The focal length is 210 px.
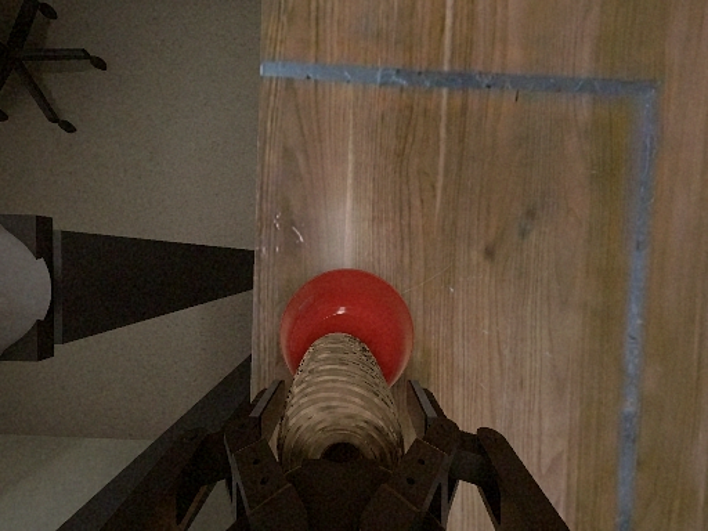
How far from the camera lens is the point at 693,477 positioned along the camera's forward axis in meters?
0.259

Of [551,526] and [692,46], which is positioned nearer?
[551,526]

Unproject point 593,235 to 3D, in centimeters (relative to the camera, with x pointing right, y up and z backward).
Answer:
(28.9, 3.6, -25.2)

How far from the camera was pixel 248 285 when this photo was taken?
70.8cm

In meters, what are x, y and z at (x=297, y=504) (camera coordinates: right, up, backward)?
(-0.017, -0.071, -0.062)

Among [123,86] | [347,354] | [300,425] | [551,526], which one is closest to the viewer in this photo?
[551,526]

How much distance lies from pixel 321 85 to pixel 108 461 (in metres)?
1.830

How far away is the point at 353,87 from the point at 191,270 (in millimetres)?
469

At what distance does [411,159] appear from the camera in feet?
0.818

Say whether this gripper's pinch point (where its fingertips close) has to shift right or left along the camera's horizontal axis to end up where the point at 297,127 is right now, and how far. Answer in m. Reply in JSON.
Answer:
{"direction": "left", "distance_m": 0.061}

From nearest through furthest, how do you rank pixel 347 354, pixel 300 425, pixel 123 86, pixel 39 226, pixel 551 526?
pixel 551 526 < pixel 300 425 < pixel 347 354 < pixel 39 226 < pixel 123 86

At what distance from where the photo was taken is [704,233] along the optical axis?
0.251m

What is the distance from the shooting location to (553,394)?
0.256m

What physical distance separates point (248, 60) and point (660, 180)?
5.232ft

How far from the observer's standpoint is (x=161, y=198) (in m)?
1.118

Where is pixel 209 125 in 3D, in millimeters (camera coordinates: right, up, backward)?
(-767, 745, -1109)

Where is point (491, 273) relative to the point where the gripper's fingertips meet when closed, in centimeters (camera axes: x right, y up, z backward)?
(17.2, 7.9, -10.1)

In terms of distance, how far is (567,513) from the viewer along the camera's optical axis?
260mm

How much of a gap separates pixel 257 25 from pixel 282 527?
1.759 meters

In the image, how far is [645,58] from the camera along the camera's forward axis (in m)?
0.246

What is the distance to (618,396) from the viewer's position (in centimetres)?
25.6

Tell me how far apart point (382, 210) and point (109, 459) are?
1.791 m

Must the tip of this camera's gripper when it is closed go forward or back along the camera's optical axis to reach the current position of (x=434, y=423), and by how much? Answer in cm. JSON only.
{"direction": "back", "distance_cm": 4.9}

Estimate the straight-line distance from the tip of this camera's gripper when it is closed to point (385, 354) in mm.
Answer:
57

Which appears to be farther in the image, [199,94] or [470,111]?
[199,94]

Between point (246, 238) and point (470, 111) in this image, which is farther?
point (246, 238)

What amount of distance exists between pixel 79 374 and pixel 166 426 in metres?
0.552
